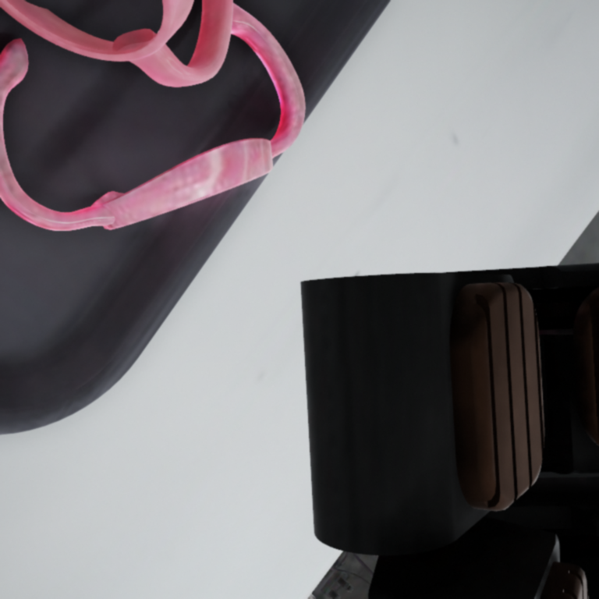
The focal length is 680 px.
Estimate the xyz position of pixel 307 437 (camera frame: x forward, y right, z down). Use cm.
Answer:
(40.7, 0.5, 8.3)

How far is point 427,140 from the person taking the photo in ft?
1.177

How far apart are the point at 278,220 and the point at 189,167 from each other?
0.115 m

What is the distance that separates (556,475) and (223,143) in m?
1.428

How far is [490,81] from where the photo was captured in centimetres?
37.2

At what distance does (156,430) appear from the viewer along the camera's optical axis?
1.049 ft

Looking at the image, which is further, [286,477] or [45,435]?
[286,477]

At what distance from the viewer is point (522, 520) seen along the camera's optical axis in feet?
0.221

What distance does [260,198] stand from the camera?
0.300 m

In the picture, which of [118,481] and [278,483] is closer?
[118,481]

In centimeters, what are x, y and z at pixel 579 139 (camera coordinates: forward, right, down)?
(46.8, 19.4, -11.1)

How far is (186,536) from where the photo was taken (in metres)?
0.371

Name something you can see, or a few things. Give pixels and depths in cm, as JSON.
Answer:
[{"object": "pink bottle handle", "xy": [141, 50], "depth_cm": 19.4}]

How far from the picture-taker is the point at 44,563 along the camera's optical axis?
0.310 m

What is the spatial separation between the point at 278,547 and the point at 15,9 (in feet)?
1.160

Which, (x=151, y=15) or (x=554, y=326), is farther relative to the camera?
(x=151, y=15)

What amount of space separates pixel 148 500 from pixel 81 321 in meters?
0.119

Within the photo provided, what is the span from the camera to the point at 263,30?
0.242 m
